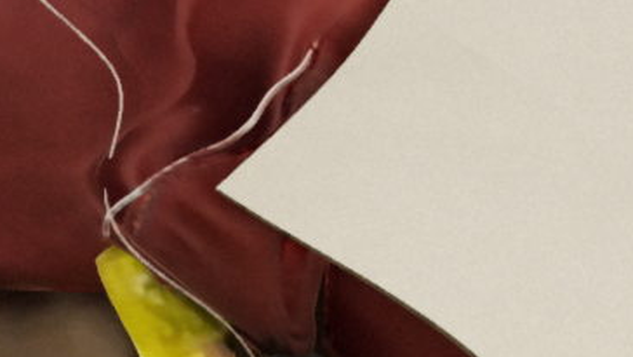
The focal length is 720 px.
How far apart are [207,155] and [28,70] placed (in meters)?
0.058

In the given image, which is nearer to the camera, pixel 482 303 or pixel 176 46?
pixel 482 303

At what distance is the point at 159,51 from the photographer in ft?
0.563

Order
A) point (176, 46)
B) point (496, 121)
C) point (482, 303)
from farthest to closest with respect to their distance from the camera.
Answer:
1. point (176, 46)
2. point (496, 121)
3. point (482, 303)

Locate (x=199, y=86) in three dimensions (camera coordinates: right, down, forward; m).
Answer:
(-0.027, -0.021, 0.168)

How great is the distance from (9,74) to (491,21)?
11.6 cm

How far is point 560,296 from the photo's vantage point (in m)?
0.131

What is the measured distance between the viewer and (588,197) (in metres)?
0.142

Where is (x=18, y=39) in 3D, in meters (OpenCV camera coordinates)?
(-0.075, -0.035, 0.184)

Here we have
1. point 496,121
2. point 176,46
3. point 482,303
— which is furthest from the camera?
point 176,46

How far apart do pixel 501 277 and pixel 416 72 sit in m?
0.046

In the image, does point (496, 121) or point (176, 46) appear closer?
point (496, 121)

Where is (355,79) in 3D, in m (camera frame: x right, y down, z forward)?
(0.008, -0.020, 0.148)

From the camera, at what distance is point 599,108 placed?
15.0 cm

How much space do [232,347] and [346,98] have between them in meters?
0.070

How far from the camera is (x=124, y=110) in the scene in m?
0.170

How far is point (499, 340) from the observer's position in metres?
0.122

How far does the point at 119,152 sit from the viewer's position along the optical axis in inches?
6.22

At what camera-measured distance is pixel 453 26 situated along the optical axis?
153 millimetres

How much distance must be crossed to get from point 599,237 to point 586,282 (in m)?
0.010

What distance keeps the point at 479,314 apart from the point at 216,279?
0.063 m

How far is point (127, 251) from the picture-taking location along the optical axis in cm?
17.2
